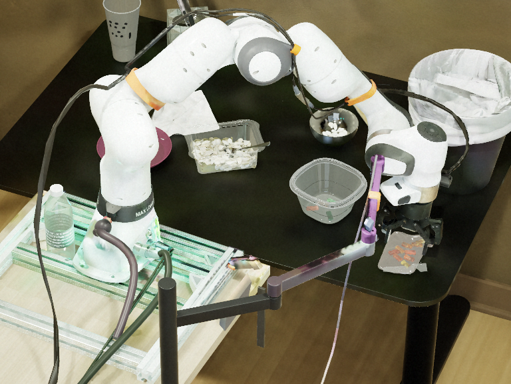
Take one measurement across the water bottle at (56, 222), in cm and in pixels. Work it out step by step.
Real size ≈ 6.3 cm
Edge pixels: (44, 223), (73, 221)
Size in pixels = √((73 − 44)² + (223 − 221)²) = 29 px
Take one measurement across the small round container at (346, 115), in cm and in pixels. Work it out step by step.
Real size ≈ 12.5 cm
Edge pixels: (312, 134), (358, 122)
Size in pixels = √((358 − 312)² + (134 − 122)²) = 48 px
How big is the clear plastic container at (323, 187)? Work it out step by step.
Real size ≈ 15.7 cm
Edge pixels: (300, 168), (352, 207)
Size in pixels = √((352 − 300)² + (207 − 168)²) = 65 px
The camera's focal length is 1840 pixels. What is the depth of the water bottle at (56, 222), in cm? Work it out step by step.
Distance from the camera = focal length × real size / size in pixels = 1840 × 6.3 / 29 = 399.7 cm
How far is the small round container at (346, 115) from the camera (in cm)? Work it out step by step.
Distance from the camera = focal length × real size / size in pixels = 1840 × 12.5 / 48 = 479.2 cm
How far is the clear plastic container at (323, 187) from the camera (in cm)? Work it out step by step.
Distance from the camera = focal length × real size / size in pixels = 1840 × 15.7 / 65 = 444.4 cm
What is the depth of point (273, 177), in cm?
451.8
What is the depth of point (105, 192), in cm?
405.6
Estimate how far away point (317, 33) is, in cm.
393.6
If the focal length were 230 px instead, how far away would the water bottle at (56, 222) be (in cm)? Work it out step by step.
Distance from the camera = focal length × real size / size in pixels = 230 × 6.3 / 29 = 50.0 cm
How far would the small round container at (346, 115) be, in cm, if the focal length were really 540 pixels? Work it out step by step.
Distance from the camera = focal length × real size / size in pixels = 540 × 12.5 / 48 = 140.6 cm
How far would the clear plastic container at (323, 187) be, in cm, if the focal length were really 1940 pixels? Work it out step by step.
Distance from the camera = focal length × real size / size in pixels = 1940 × 15.7 / 65 = 468.6 cm
